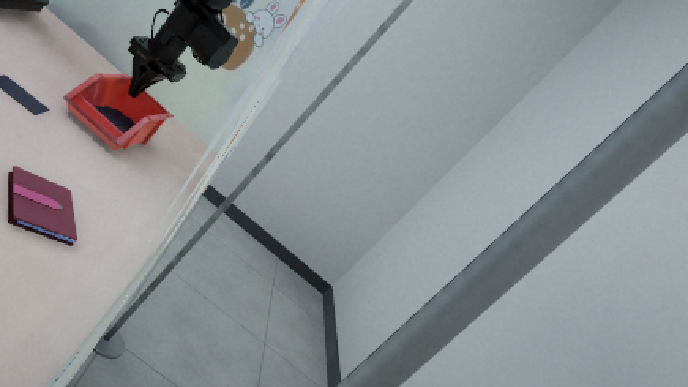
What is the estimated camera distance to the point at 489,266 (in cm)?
24.1

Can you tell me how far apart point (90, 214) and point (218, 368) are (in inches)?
55.56

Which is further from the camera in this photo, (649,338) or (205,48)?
(649,338)

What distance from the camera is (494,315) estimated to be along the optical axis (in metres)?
1.956

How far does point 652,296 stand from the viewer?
1507 millimetres

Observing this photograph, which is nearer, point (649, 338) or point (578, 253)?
point (649, 338)

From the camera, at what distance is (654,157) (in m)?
0.229

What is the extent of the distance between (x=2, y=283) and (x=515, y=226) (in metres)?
0.488

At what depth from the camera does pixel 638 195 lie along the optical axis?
183.5 cm

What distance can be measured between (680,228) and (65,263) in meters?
1.621

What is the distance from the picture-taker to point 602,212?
6.270 feet

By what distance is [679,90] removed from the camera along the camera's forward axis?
0.740 ft

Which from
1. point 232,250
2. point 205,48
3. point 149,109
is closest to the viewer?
point 205,48

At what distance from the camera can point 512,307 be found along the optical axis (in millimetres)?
1915

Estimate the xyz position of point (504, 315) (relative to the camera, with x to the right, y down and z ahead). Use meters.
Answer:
(0.553, 0.426, 1.917)

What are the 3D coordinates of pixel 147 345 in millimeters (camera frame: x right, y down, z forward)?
(-672, 517, 1758)

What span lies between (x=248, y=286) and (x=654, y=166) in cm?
180.5
